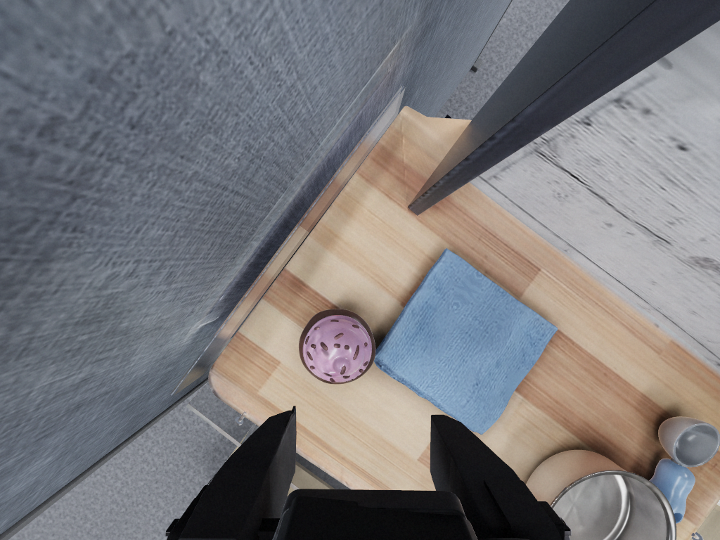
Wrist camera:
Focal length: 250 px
For the fingertips to be even with pixel (571, 302), the arm must advance ten centimetres.
Measured against the claw, the blue folded cloth @ (498, 336) lies right.
Pixel (451, 313) sits eleven centimetres from the gripper's fingertips.
The side offset from the fingertips to pixel (571, 302) works out to seventeen centimetres right.
To bring the tool in line with pixel (394, 451), nudge it right.
The approach depth from the fingertips to the blue folded cloth @ (498, 336) is about nine centimetres.
